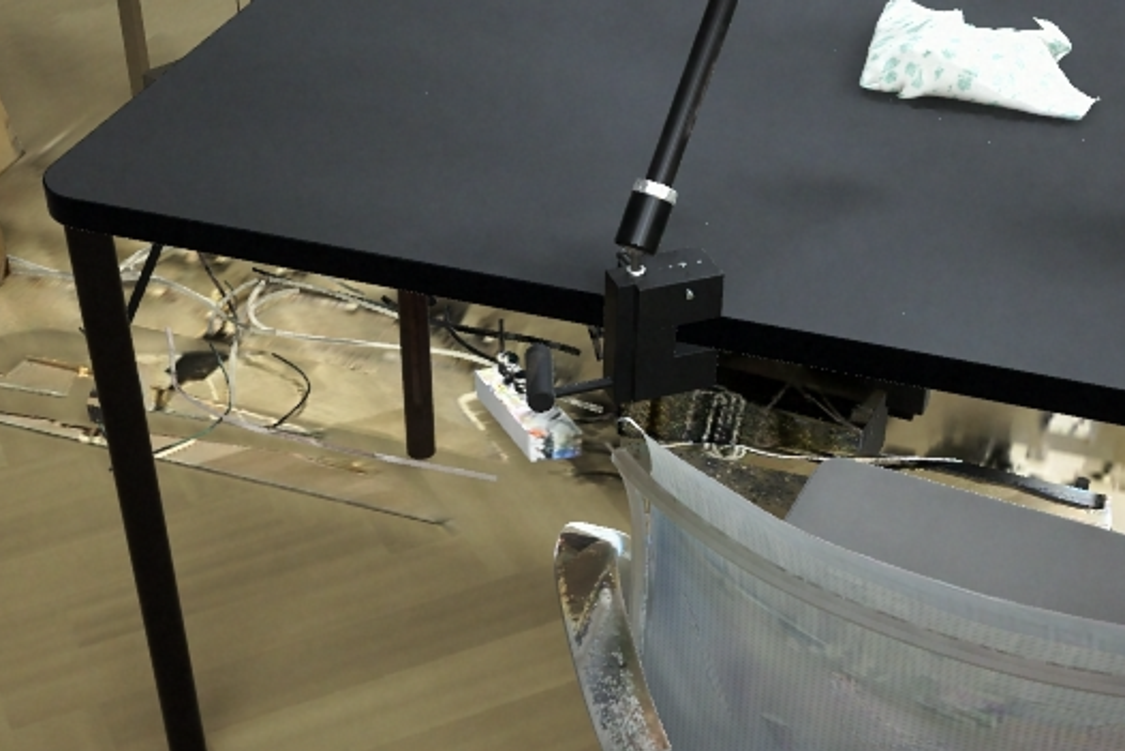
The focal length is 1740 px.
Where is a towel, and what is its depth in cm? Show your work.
Location: (925, 41)
Opposite edges: (870, 44), (1060, 71)
Apparent span = sqrt((1060 - 870)^2 + (71 - 44)^2) = 192 px
Real span: about 16.5 cm
Distance from the camera = focal length * real span / apparent span = 1740 * 16.5 / 192 = 149.5 cm
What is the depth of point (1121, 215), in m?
1.362
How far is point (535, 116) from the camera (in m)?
1.517
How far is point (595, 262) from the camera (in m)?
1.319
